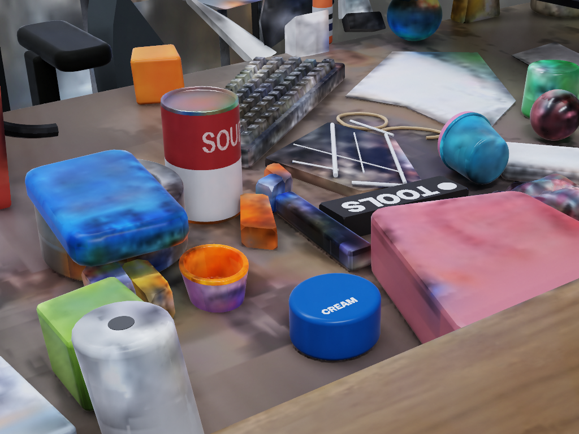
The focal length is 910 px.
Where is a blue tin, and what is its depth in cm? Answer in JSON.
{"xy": [335, 327], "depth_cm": 55.1}
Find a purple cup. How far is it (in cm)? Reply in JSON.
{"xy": [197, 295], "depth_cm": 61.7}
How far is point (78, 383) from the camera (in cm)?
51.7
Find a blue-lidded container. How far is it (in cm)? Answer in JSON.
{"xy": [87, 192], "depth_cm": 63.3}
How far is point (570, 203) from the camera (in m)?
0.70
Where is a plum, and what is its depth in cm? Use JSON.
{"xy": [558, 104], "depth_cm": 85.1}
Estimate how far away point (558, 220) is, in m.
0.62
